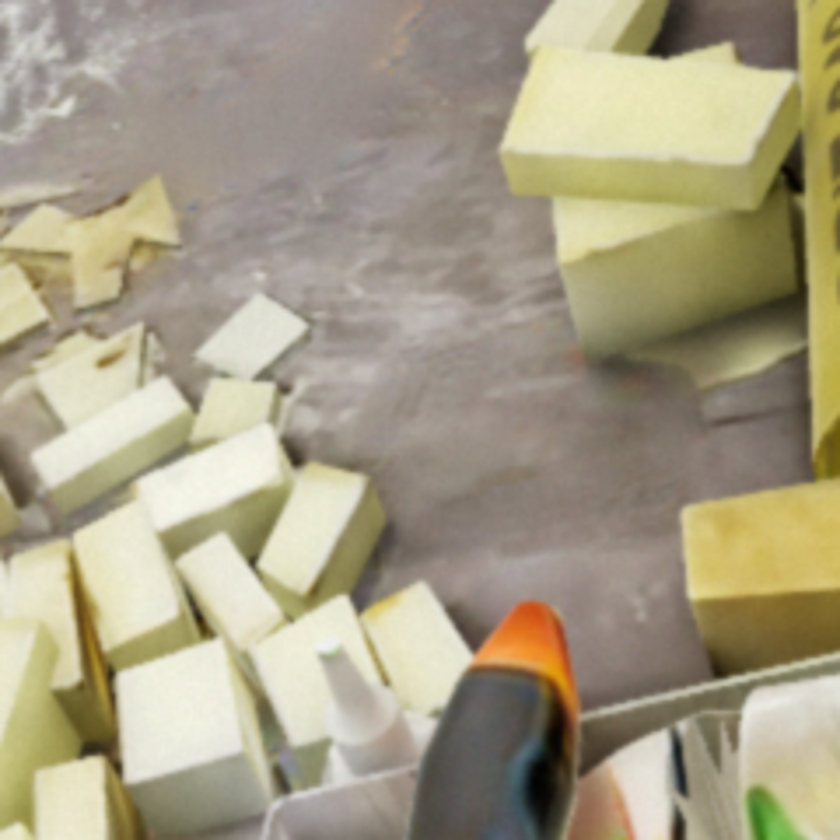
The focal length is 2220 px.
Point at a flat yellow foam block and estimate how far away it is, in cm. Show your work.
Position in the image: (691, 110)
Edge pixels: (511, 118), (790, 146)
Size in pixels = √((790 − 511)² + (146 − 118)²) = 280 px
Physical size ≈ 7.0 cm
Distance = focal length × physical size / size in pixels = 2220 × 7.0 / 280 = 55.5 cm
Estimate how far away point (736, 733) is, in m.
0.428
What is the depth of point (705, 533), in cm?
46.3
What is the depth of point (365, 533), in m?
0.533
